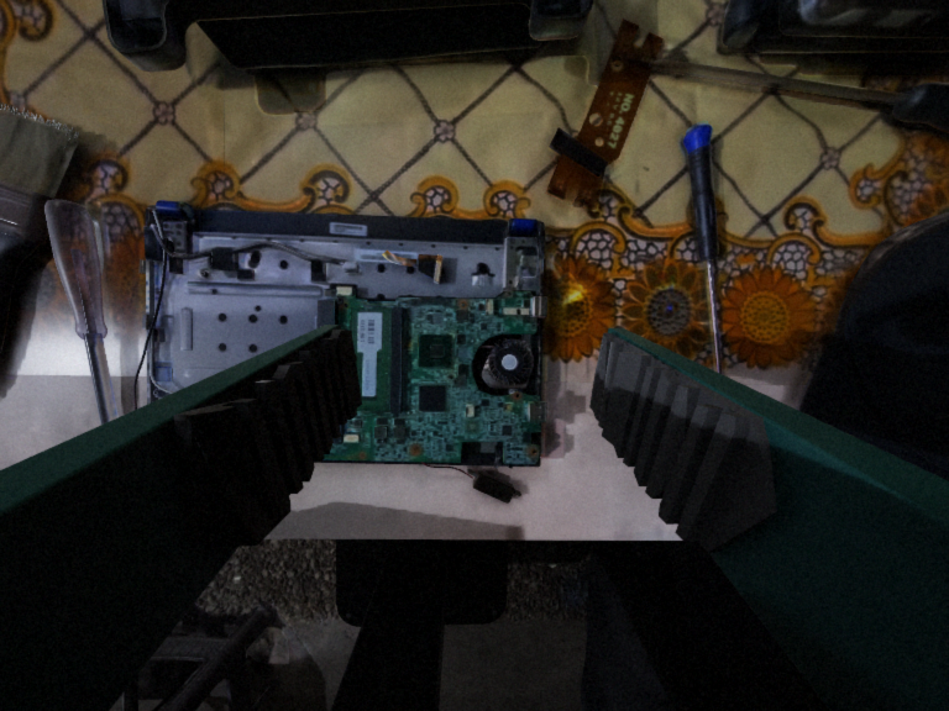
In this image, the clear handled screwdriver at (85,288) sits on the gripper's left.
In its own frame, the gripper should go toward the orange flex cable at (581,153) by 7.8 cm right and 9.7 cm up.
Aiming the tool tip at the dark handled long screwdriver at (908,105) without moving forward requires 31.6 cm right and 13.0 cm up.
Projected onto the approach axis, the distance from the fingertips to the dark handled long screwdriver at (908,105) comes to 18.1 cm.
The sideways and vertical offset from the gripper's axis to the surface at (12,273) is 32.0 cm left and 1.6 cm up.
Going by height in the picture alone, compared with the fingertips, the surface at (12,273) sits higher.
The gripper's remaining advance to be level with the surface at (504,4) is 16.9 cm.
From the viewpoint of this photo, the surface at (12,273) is 19.2 cm away.
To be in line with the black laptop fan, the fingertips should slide 2.1 cm right.
